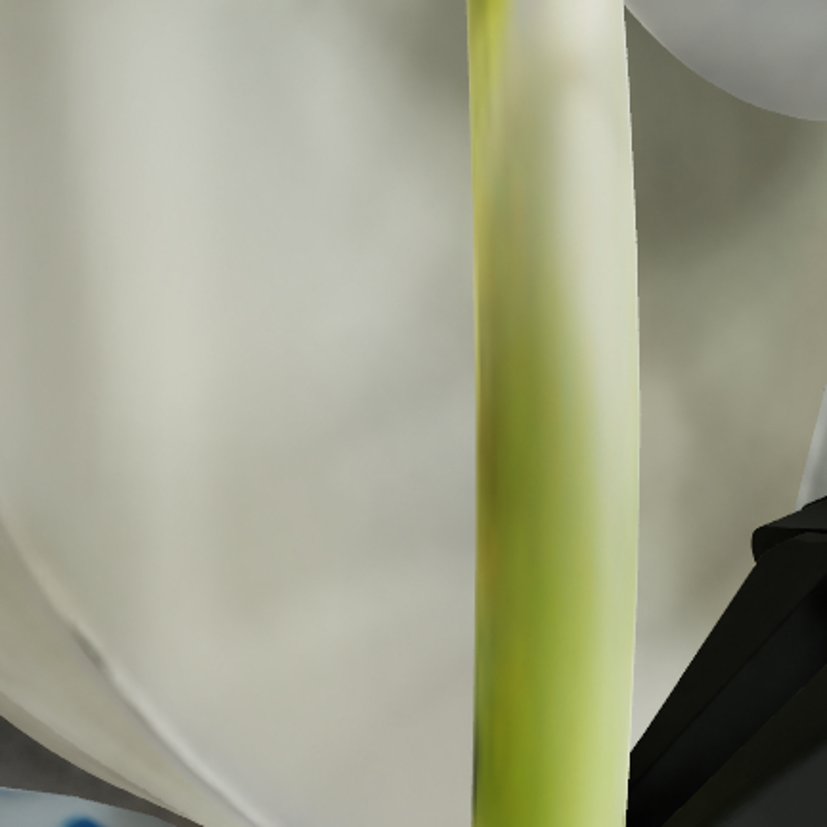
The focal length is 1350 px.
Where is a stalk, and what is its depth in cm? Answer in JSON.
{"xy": [569, 186], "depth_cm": 15.9}
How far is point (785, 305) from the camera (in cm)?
29.7
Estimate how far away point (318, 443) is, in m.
0.226
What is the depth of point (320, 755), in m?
0.223
